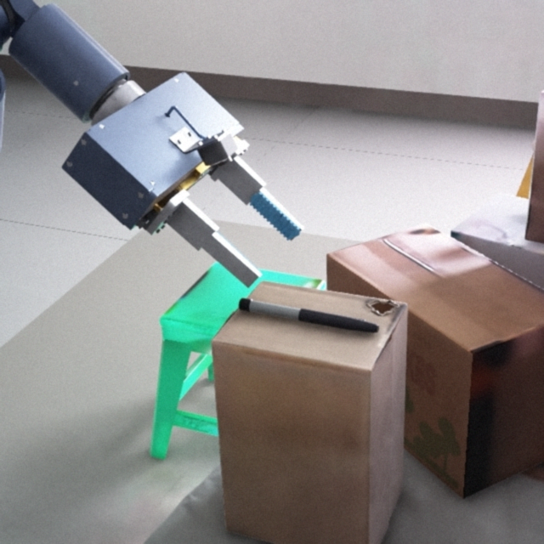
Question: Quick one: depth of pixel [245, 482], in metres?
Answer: 0.88

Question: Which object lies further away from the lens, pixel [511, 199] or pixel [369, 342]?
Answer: pixel [511, 199]

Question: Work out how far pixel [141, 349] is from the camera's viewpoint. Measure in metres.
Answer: 2.16

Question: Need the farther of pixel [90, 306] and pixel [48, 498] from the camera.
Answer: pixel [90, 306]

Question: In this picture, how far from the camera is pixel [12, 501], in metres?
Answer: 1.73

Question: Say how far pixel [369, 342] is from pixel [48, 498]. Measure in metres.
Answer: 1.09

